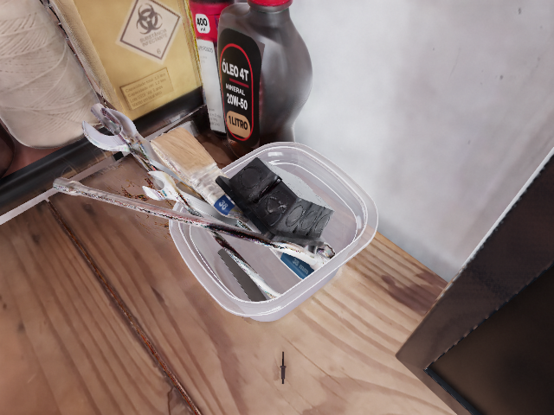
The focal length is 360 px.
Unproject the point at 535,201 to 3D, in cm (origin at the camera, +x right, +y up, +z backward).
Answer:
(8.5, 0.2, -11.8)

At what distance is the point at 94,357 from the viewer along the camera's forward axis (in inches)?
14.58

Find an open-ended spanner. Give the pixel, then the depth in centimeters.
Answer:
[129,139], 34.3 centimeters

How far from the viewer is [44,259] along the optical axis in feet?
1.452

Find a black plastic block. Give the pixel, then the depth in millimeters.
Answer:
(276,205), 313 millimeters

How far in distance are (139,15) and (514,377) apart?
482mm

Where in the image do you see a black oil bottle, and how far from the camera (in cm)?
[262, 59], 37.3 cm

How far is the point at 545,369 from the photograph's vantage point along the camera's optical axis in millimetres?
170

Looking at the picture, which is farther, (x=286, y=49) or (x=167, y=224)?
(x=167, y=224)

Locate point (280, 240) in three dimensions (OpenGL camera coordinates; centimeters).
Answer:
(0.3, -2.9, -31.4)

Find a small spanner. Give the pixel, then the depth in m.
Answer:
(205, 207), 0.349 m

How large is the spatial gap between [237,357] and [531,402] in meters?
0.251

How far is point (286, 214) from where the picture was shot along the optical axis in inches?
12.16

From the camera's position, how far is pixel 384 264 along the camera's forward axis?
414mm

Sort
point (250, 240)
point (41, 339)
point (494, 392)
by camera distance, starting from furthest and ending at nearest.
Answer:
point (41, 339)
point (250, 240)
point (494, 392)

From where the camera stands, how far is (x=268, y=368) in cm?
35.8

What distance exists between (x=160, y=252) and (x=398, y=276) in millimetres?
284

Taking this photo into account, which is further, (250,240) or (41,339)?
(41,339)

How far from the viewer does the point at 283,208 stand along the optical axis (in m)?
0.310

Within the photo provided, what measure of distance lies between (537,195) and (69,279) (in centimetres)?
46.0

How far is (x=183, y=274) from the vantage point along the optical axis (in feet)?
1.393
